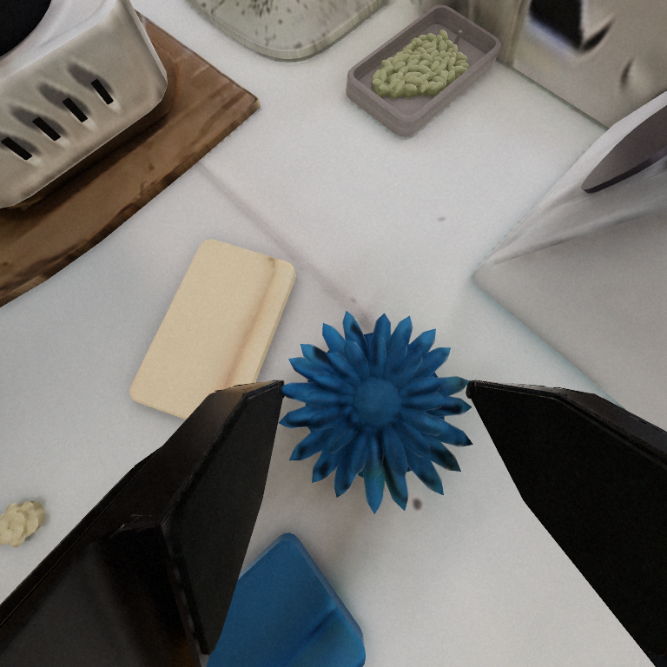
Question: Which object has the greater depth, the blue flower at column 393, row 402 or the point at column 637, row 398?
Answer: The point at column 637, row 398

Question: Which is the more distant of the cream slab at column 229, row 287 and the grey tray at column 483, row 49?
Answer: The grey tray

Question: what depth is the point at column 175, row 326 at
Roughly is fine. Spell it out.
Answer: Twelve centimetres

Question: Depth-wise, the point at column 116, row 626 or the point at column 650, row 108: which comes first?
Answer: The point at column 116, row 626

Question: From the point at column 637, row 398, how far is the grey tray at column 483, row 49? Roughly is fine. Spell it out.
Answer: Twenty-four centimetres

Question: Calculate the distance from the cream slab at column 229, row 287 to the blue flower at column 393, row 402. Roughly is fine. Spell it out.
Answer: Ten centimetres

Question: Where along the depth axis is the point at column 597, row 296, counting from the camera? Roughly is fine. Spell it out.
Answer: Nine centimetres

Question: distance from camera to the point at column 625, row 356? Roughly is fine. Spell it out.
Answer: Ten centimetres

